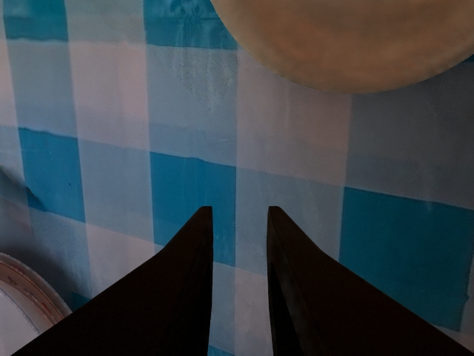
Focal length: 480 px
the spot at (452, 23) L-R distance from jaws (millimetres; count left as positive) = -65
lateral gap from the gripper to the spot at (382, 85) (millimetres; use signs: + is left) = -44
L/R offset from the gripper to the spot at (400, 26) (millimetres; use signs: + is left) = -56
the spot at (452, 23) along-axis offset from the fingertips (millimetres) = 47
